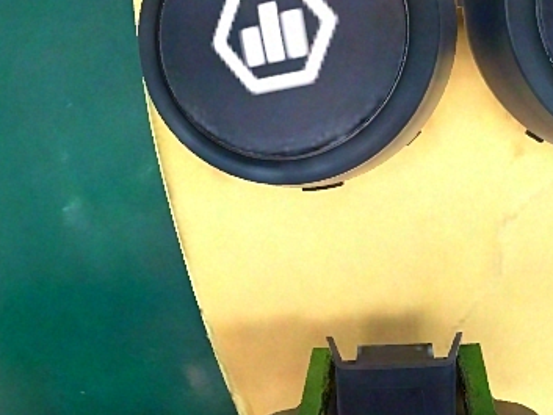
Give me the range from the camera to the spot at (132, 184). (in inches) around 11.6 inches
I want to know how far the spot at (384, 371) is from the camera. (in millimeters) around 132 millimeters
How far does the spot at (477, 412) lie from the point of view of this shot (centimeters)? around 10.9 centimeters
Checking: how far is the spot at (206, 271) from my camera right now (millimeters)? around 180 millimeters
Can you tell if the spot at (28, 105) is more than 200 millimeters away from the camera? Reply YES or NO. YES
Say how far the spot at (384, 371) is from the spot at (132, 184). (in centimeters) around 21.1 centimeters
